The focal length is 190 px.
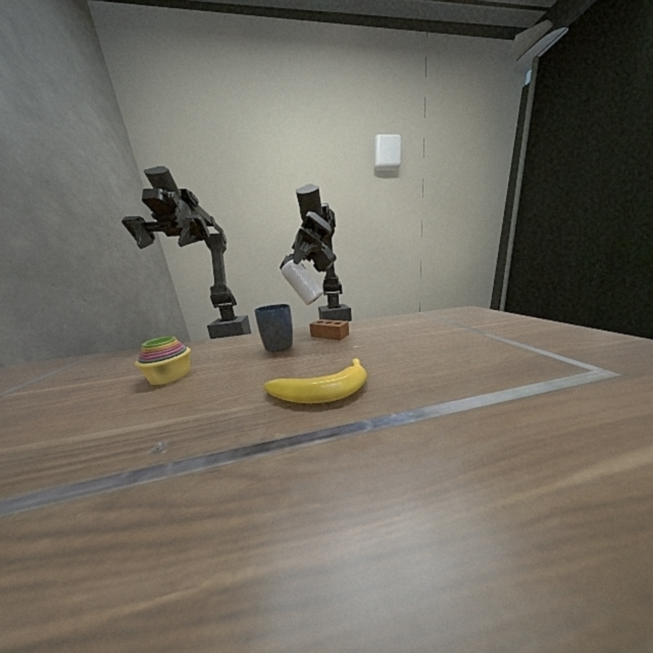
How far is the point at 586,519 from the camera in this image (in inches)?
5.29

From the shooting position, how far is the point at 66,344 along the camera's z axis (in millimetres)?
698

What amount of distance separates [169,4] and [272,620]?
2.182m

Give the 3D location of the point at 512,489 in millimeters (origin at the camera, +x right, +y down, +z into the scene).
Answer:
(149, 130, 155)

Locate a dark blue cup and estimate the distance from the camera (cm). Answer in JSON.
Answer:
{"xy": [268, 317], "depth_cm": 43.3}

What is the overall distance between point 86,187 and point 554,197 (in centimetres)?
260.4

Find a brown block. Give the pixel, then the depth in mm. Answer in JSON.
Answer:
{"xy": [329, 332], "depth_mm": 522}

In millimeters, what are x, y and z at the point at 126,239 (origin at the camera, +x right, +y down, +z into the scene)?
(-1039, -452, 1010)

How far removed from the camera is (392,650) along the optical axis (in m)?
0.095

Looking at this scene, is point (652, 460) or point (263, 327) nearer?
point (652, 460)

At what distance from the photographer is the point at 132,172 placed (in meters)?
1.111

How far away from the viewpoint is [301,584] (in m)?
0.118

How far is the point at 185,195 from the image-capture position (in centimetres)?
58.7

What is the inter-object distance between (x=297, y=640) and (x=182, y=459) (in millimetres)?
178

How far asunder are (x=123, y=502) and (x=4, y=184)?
108.4 cm

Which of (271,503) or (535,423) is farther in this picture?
(535,423)

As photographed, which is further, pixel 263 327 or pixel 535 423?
pixel 263 327

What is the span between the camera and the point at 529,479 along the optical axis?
161 mm

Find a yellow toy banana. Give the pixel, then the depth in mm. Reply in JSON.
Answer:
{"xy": [295, 387], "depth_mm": 271}

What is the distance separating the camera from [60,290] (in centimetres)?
70.1
